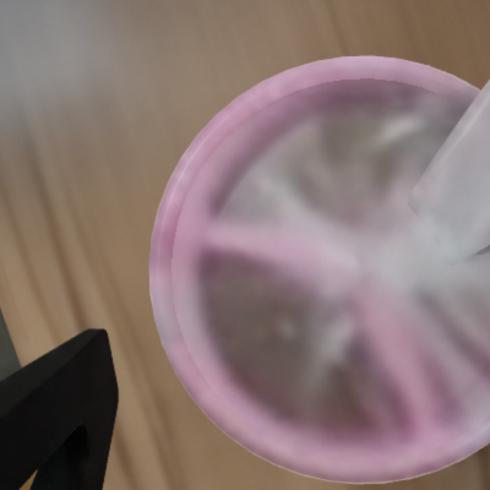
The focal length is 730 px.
**Which direction, left or right, aligns the end effector with pixel [226, 195]? Return JSON.**
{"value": "left"}

**Given the gripper's current pointing direction, how far ahead of the fingertips is pixel [431, 131] in cm? A rough figure will do. Return JSON.**
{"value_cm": 1}

**What's the z-distance of pixel [399, 107] from the camera in cm? A rough figure will do. Return JSON.**
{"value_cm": 10}

